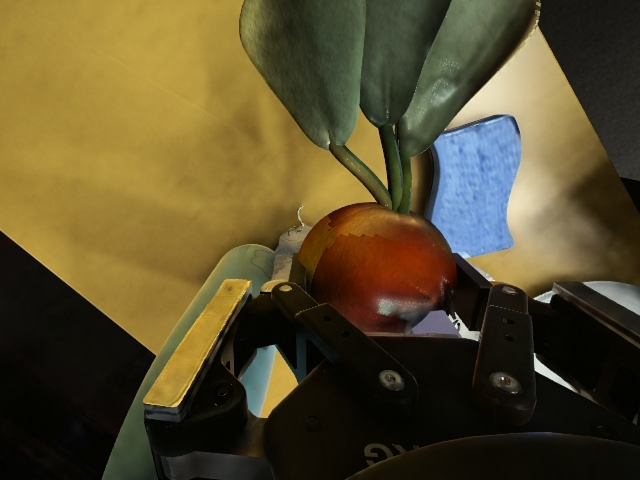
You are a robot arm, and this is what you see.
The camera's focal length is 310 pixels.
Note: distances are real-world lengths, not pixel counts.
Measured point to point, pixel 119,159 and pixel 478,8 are 27 centimeters apart.
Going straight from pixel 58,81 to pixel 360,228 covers 28 centimeters.
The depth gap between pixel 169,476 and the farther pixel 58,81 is 16 centimeters.
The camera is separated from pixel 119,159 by 26 centimeters.
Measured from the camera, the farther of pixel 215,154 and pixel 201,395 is pixel 215,154.
